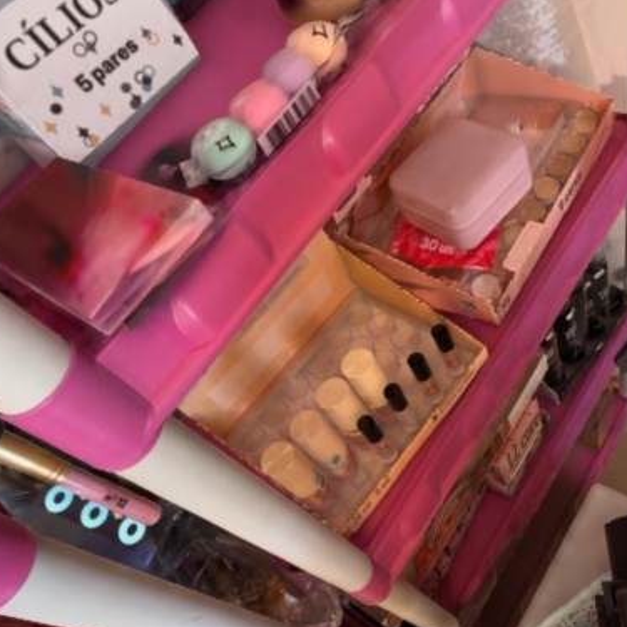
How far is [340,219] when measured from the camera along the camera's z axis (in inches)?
21.49

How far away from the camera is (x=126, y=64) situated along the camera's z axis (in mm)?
297

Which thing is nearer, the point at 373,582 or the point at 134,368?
the point at 134,368

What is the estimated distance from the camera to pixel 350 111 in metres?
0.258

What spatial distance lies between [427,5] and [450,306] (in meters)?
0.297

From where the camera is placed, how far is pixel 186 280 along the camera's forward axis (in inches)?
8.88

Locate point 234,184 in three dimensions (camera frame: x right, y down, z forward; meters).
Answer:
(-0.030, -0.051, 0.236)

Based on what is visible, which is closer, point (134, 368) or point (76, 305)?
point (76, 305)

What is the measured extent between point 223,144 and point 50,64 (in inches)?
4.02

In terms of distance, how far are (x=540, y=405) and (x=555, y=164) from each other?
0.344 metres

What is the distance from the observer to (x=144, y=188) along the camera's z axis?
0.226 m

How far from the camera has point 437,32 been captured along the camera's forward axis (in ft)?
0.951

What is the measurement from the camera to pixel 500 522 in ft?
2.230

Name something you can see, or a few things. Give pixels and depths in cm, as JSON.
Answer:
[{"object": "pale pink case", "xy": [468, 156], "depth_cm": 50.9}]

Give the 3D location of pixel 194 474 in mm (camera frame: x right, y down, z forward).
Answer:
(-52, 72, 250)

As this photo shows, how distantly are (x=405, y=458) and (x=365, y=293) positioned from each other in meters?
0.196

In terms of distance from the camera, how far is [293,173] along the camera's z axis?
0.252 meters

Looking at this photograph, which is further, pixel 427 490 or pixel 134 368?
pixel 427 490
